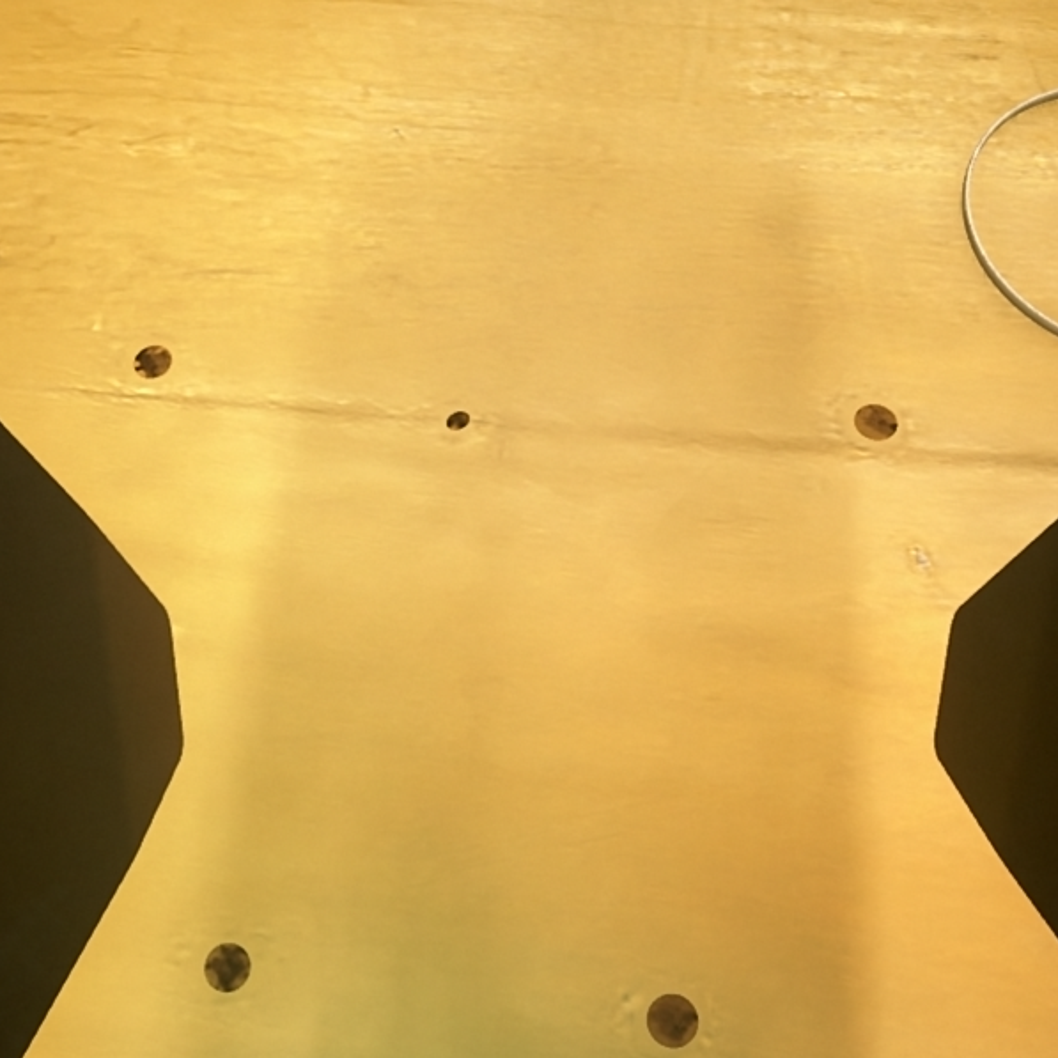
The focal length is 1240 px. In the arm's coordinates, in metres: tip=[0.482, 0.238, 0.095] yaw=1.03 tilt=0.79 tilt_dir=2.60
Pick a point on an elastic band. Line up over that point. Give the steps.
Elastic band: at (1046, 96)
Going straight down, the gripper lands at: (528, 931)
Error right in the image ≈ 0.128 m
Error up in the image ≈ 0.196 m
Image right, in the arm's axes = (cos(yaw), sin(yaw)) = (cos(1.03), sin(1.03)) = (0.515, 0.857)
Image up, in the arm's axes = (-sin(yaw), cos(yaw)) = (-0.857, 0.515)
Move = error right * image right + error up * image up = 0.128 * (0.515, 0.857) + 0.196 * (-0.857, 0.515) = (-0.102, 0.211) m
Target = tip + move = (0.482, 0.238) + (-0.102, 0.211) = (0.380, 0.449) m
Length of the move = sqrt((-0.102)^2 + 0.211^2) = 0.234 m
Lined up to begin with (within 0.02 m)? 0.234 >= 0.02, so no
